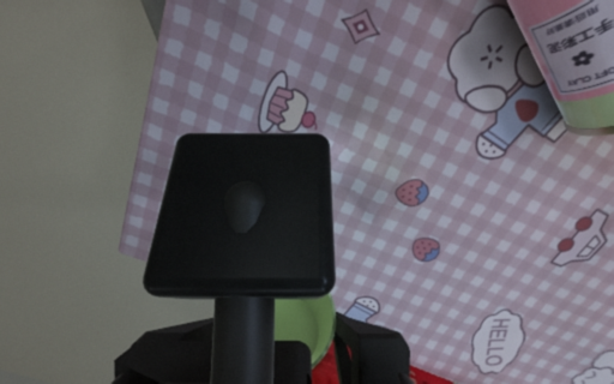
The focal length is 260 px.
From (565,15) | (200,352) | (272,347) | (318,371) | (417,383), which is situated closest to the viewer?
(272,347)

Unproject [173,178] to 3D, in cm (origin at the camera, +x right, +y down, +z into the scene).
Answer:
(-3.3, -0.3, 6.3)

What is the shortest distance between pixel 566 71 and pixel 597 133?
55mm

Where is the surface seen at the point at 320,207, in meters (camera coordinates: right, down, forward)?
(0.003, 0.003, 0.060)

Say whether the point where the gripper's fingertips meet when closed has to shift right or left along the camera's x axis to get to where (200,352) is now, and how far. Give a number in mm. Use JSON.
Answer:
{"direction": "left", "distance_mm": 25}

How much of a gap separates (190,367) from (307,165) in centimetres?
8.5

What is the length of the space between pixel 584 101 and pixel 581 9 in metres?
0.06

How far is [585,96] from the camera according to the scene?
0.18 metres

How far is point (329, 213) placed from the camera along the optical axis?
6.0 centimetres

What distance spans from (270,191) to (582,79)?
24.4cm

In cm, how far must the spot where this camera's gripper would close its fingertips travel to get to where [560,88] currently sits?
26.5

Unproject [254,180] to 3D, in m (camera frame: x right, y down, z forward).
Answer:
(-0.013, -0.003, 0.062)

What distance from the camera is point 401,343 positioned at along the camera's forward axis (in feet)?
0.34

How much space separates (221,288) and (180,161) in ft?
0.11

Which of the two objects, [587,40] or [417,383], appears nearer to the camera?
[587,40]

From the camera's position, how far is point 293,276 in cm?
5.3

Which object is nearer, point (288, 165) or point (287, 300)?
point (288, 165)

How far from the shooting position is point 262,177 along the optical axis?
0.206ft

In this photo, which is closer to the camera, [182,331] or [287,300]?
[182,331]

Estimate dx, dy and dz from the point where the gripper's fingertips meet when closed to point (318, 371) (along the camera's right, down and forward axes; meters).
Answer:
(0.036, 0.241, 0.297)

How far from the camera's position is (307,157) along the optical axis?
65 millimetres

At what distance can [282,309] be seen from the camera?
197mm

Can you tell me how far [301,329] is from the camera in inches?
7.41

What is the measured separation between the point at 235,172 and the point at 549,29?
0.24 metres

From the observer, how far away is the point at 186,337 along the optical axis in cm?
10.6

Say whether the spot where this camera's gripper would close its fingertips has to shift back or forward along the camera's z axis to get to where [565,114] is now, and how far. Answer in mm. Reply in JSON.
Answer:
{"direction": "forward", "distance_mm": 31}

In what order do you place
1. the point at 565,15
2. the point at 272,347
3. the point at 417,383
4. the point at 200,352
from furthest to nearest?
the point at 417,383, the point at 565,15, the point at 200,352, the point at 272,347
